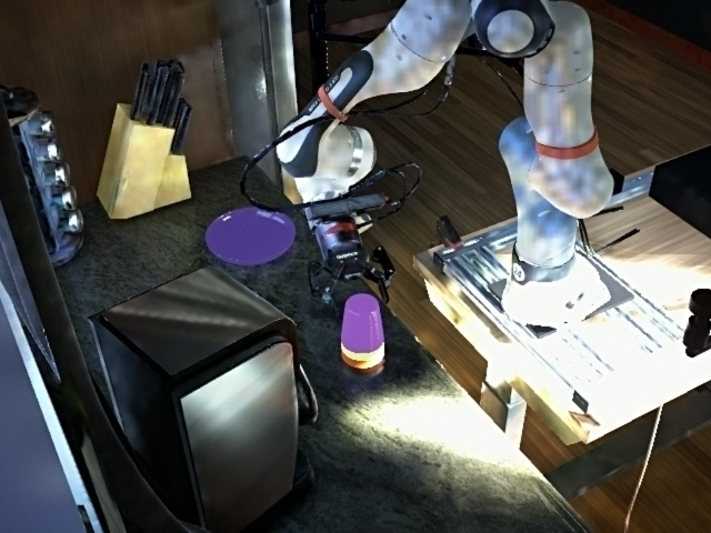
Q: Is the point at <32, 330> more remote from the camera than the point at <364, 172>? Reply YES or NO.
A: NO
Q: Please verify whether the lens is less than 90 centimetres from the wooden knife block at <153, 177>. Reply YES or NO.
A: NO
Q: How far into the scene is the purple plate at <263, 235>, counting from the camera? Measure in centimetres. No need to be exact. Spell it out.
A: One hundred eighty-three centimetres
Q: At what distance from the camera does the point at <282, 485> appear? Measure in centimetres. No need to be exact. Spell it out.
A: One hundred twenty-six centimetres
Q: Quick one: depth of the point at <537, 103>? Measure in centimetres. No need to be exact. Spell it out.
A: One hundred forty-one centimetres
